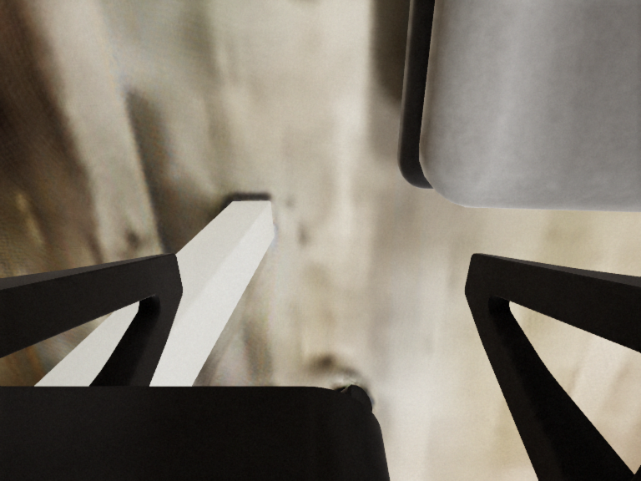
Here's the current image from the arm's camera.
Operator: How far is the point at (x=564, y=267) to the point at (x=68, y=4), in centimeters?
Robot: 52.0 cm
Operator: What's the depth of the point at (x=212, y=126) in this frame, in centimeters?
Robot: 41.5 cm
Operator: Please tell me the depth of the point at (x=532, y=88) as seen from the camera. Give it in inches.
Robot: 7.2 in
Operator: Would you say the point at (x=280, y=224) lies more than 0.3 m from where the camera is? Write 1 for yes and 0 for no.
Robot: 1
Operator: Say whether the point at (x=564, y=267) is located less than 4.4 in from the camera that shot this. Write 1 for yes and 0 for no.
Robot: 1
